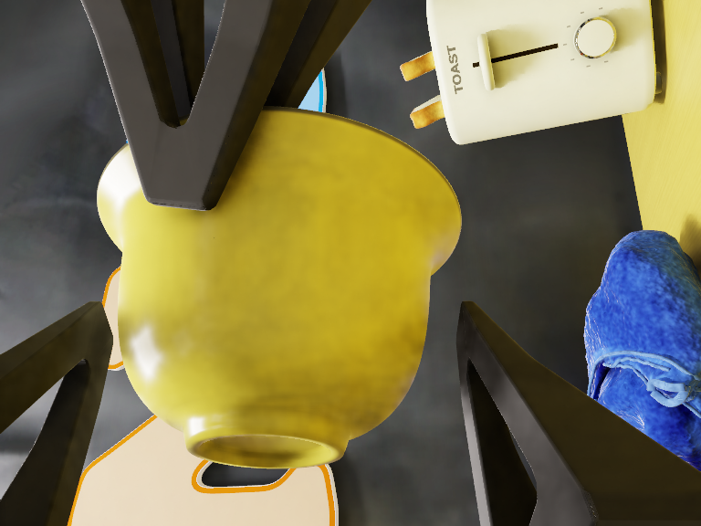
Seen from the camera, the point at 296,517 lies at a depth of 59.4 cm.
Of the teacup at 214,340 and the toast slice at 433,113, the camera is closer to the teacup.
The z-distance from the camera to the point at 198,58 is 13.4 cm.
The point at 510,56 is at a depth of 45.6 cm.
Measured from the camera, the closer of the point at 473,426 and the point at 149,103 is the point at 149,103.
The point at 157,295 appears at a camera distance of 11.6 cm.
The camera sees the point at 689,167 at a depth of 41.4 cm.
